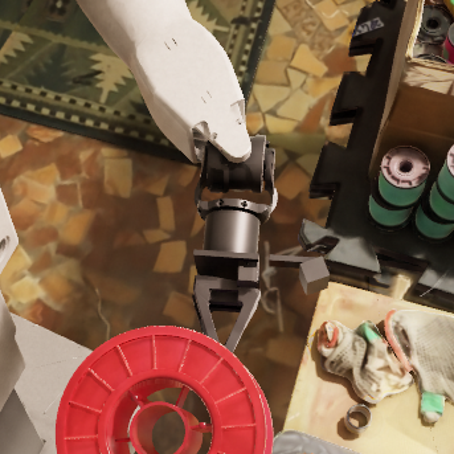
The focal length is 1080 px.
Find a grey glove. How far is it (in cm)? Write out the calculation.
Location: (377, 368)
Endpoints: (329, 320), (384, 396)
Apparent span = sqrt((384 - 329)^2 + (396 - 320)^2) = 94 px
True span: about 12.1 cm
Depth = focal length * true span / apparent span = 1080 * 12.1 / 94 = 139.0 cm
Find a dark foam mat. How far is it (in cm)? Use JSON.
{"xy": [356, 89], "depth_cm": 161.1}
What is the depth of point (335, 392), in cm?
140.8
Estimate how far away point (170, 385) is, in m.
1.079
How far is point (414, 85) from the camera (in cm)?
131.5
